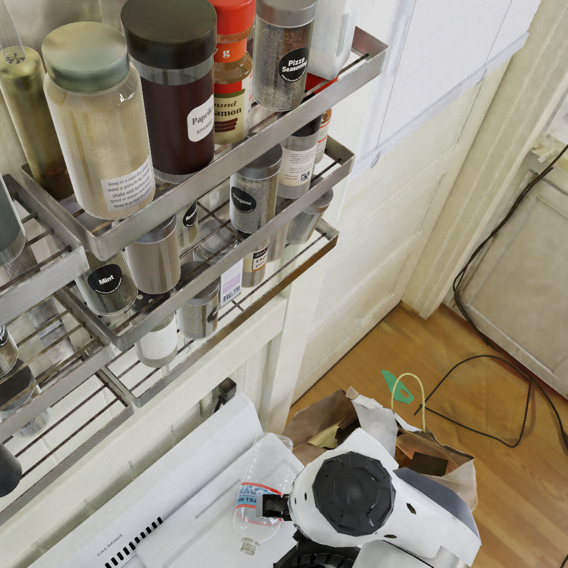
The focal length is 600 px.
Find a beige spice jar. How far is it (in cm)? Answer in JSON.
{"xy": [91, 141], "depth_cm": 34.8}
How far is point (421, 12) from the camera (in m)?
0.926
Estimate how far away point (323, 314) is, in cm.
169.6
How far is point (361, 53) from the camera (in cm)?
54.2
